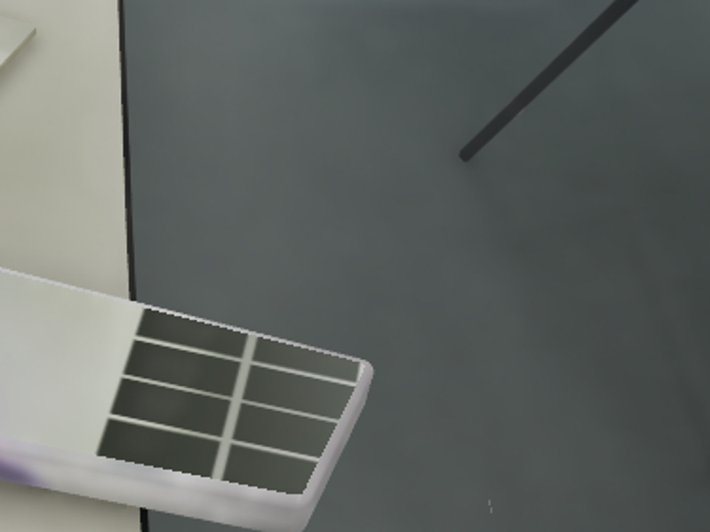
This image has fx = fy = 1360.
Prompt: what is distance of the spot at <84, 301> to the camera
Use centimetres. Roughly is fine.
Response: Roughly 41 centimetres from the viewpoint.

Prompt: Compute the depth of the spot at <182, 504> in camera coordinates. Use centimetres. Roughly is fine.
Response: It's 38 centimetres away.

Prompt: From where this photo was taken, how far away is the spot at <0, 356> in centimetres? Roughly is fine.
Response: Looks like 40 centimetres.

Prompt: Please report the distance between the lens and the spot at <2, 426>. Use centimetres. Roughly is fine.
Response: I'd estimate 38 centimetres.

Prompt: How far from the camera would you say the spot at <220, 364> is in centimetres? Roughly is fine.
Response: Estimated at 41 centimetres.

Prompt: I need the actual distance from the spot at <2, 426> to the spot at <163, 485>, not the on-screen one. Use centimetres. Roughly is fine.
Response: About 5 centimetres.

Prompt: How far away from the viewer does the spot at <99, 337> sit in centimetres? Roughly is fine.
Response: 41 centimetres, roughly.

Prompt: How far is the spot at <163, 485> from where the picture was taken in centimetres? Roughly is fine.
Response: Roughly 38 centimetres.

